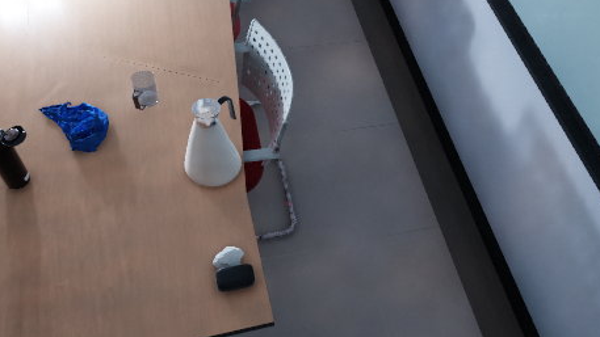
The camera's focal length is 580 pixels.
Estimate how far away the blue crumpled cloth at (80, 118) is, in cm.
171.0
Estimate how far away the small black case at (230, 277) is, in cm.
145.7
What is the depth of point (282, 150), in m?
2.764
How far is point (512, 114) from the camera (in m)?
2.233
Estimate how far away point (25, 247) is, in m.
1.552
